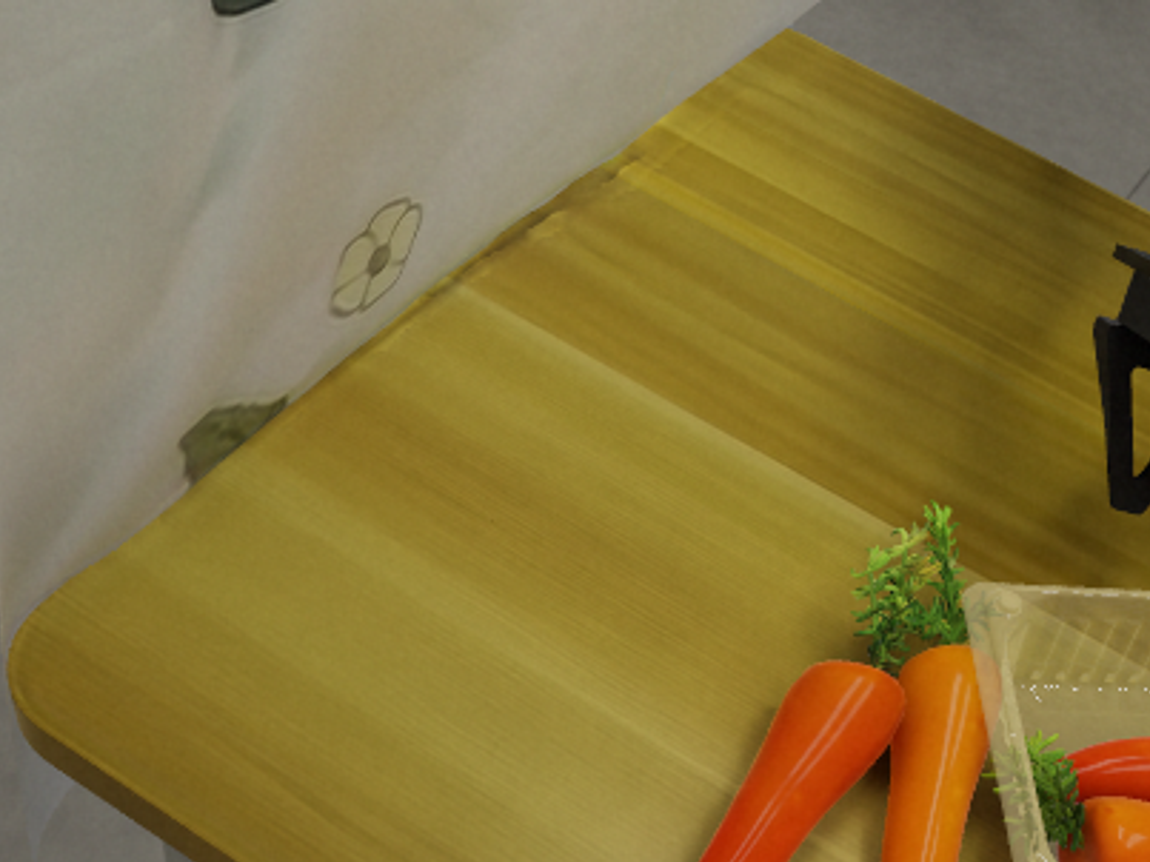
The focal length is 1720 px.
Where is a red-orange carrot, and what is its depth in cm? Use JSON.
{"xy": [831, 737], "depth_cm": 64.0}
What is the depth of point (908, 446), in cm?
80.6
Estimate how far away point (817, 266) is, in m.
0.878
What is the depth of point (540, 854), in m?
0.628
